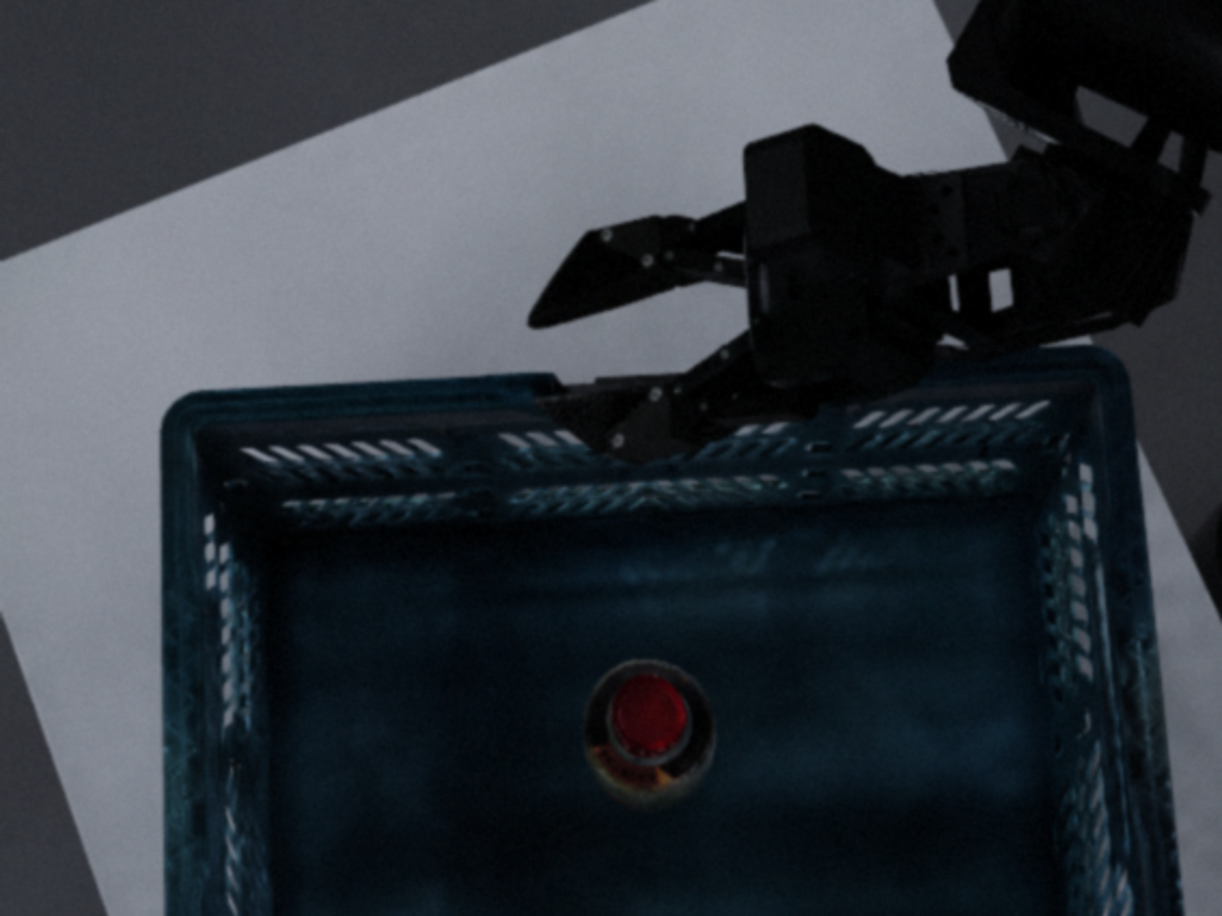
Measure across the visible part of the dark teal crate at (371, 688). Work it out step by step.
Real size ≈ 43.4 cm
Opposite edges: (161, 744), (1161, 689)
Size in the image = √((1161 - 161)² + (744 - 689)²) = 1002 px
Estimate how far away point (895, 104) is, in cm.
152.1
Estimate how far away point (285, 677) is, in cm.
142.9
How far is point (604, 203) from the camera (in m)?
1.504
